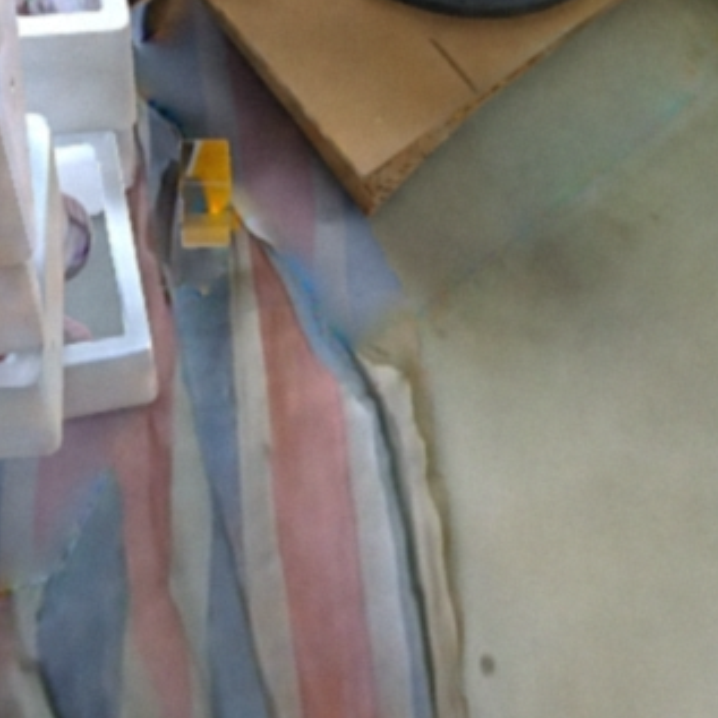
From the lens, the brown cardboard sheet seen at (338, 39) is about 1024 millimeters away.
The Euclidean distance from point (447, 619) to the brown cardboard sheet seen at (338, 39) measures 552 millimeters.
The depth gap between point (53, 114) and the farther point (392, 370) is 157 millimeters.
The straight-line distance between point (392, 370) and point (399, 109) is 256 millimeters.
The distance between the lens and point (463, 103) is 1023 millimeters.
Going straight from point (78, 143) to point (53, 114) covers 44 millimeters.
